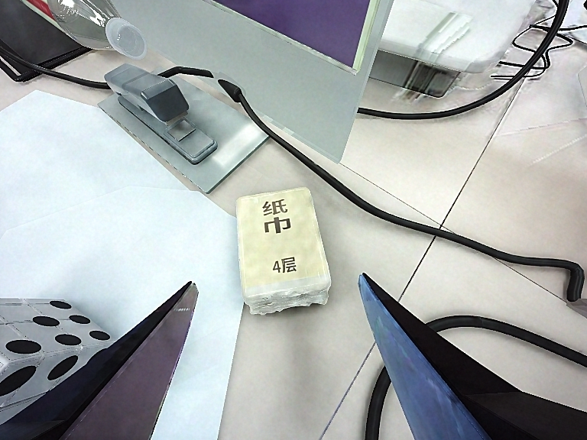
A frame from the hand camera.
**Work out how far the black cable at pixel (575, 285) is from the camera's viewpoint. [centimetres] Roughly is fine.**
14

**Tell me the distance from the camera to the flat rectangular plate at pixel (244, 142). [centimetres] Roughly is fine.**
20

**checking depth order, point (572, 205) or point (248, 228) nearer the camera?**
point (248, 228)

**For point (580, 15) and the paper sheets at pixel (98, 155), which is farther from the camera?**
point (580, 15)

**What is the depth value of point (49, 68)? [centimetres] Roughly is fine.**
25

